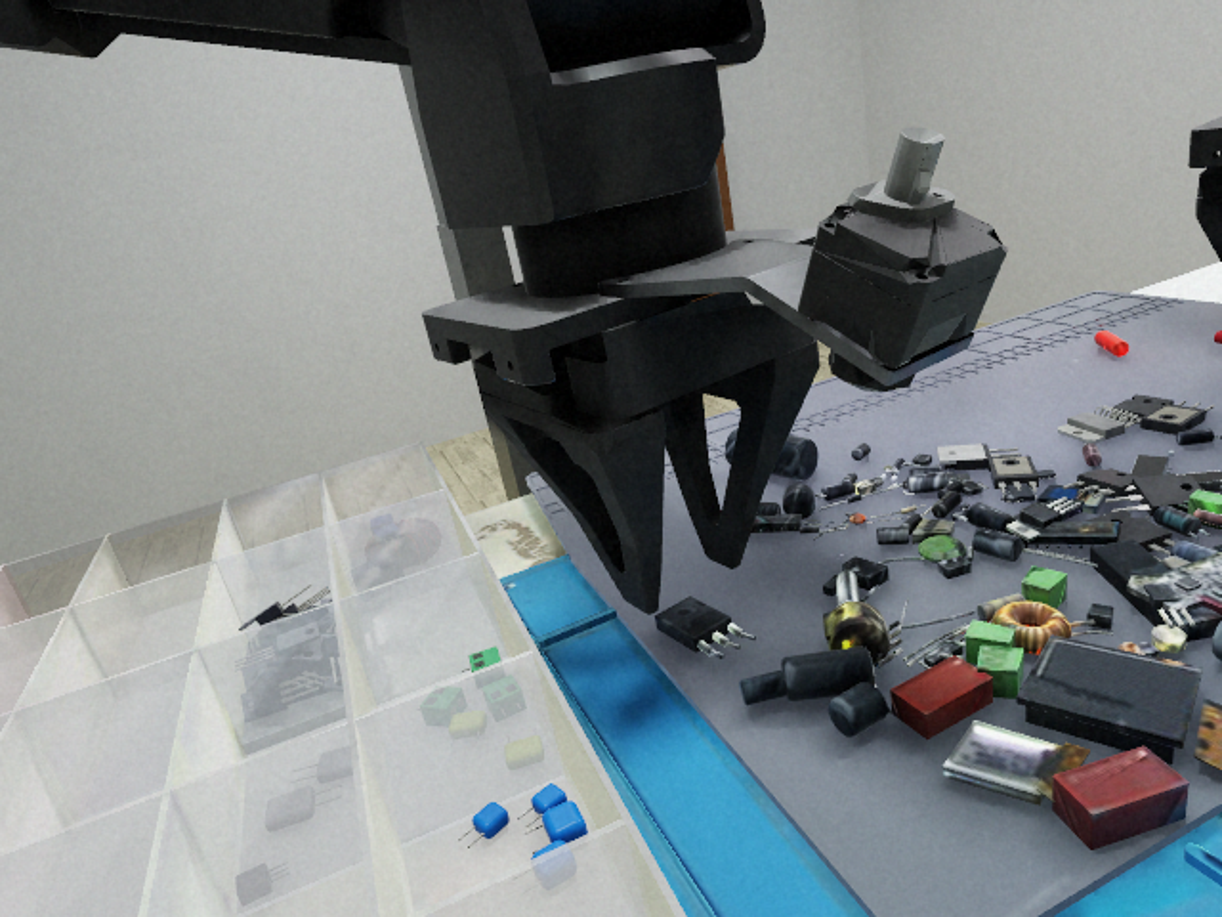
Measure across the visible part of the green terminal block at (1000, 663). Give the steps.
True size: about 1.4 cm
Edges: (1000, 645), (1000, 697)
Apparent size = 697 - 645 = 52 px
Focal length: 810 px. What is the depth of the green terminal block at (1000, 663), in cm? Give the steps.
Distance from the camera = focal length * true size / apparent size = 810 * 1.4 / 52 = 21.8 cm
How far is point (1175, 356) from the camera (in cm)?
41.7
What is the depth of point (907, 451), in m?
0.37
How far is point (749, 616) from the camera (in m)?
0.28
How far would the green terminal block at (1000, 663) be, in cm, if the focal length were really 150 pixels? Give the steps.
Distance from the camera = focal length * true size / apparent size = 150 * 1.4 / 52 = 4.0 cm
